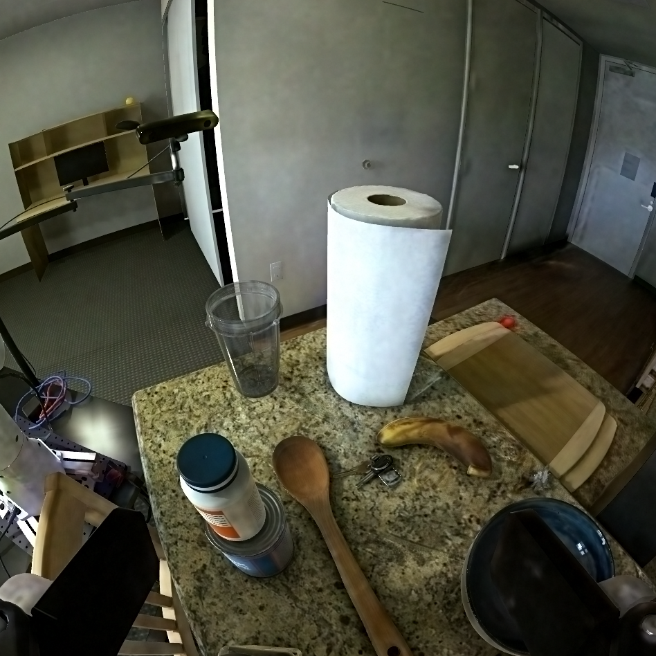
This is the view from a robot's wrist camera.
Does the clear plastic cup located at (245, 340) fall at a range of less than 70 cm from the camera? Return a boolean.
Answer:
true
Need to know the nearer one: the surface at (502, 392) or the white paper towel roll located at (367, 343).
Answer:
the white paper towel roll located at (367, 343)
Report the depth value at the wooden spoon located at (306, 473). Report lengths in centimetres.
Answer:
40.5 cm
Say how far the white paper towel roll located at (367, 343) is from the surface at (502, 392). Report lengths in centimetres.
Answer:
37.3 cm
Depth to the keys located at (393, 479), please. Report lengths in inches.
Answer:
16.0 in
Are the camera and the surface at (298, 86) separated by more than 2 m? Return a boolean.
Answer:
false
